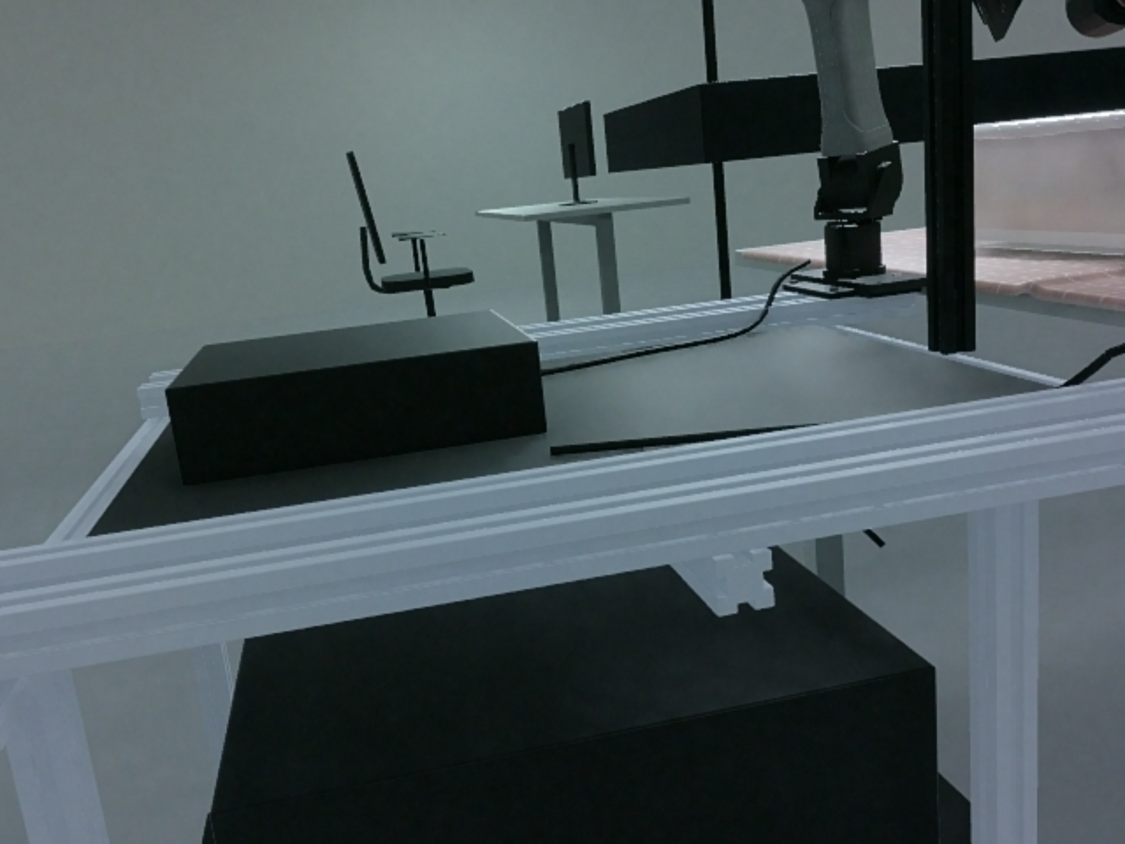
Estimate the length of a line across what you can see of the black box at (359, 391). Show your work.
Actual span: about 25.7 cm
Edges: (170, 419), (539, 365)
Apparent span = sqrt((539 - 170)^2 + (419 - 365)^2) = 373 px
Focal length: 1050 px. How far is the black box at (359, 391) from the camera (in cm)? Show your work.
Distance = focal length * actual span / apparent span = 1050 * 25.7 / 373 = 72.3 cm
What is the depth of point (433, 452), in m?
0.752
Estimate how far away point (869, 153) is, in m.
1.146
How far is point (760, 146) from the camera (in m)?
1.924
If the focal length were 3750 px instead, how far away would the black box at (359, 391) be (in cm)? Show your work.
Distance = focal length * actual span / apparent span = 3750 * 25.7 / 373 = 258.4 cm
